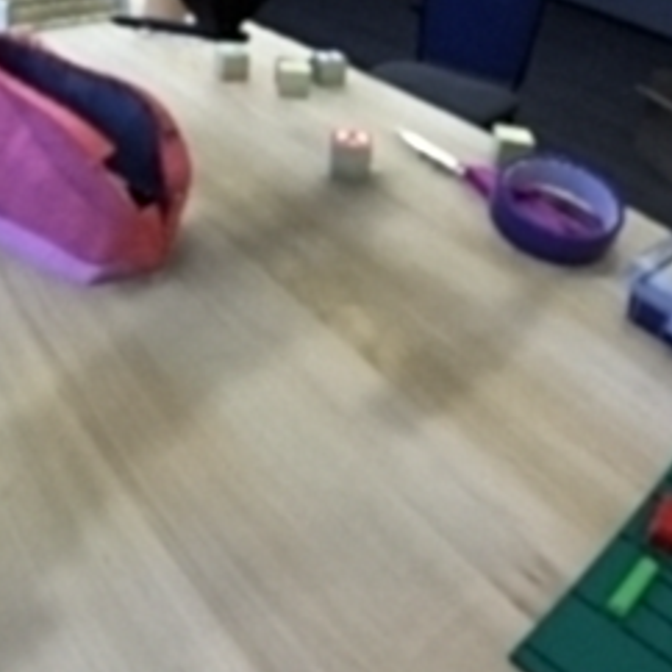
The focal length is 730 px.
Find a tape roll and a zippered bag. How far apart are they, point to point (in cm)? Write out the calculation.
Tape roll: pixel (509, 217), depth ≈ 46.3 cm
Zippered bag: pixel (15, 123), depth ≈ 36.5 cm
Difference in the image plane ≈ 28.9 cm
Depth difference = 46.3 - 36.5 = 9.8 cm
Straight-line distance = √(difference in the image plane² + depth difference²) = √(28.9² + 9.8²) = 30.5 cm
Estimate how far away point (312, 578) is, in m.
0.25
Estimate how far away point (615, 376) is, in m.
0.37
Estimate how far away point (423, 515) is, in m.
0.28
